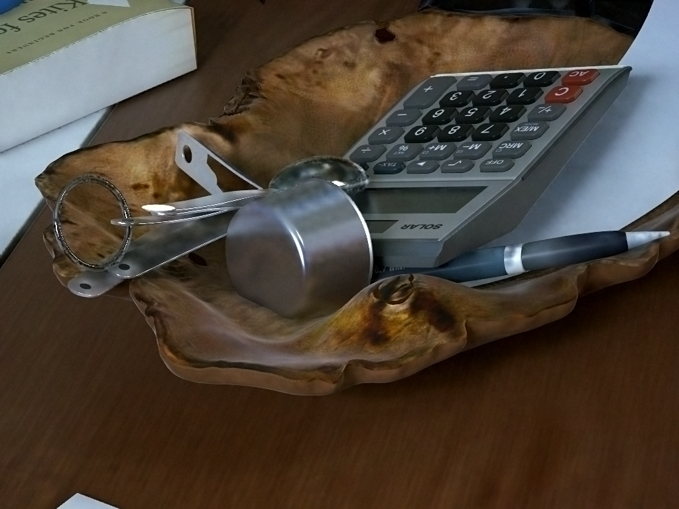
The Euclidean distance from the calculator seen at (449, 134) to the small measuring cup seen at (296, 259) measures 12.4 cm.
The metal measuring spoons seen at (181, 222) lies at roughly 94.2 cm from the camera.
The spot at (14, 261) lies at a distance from the metal measuring spoons seen at (181, 222) of about 10.9 cm.
The distance from the camera to the calculator seen at (449, 134) is 99.3 cm.
Measured from the camera, the small measuring cup seen at (296, 259) is 89.6 cm away.
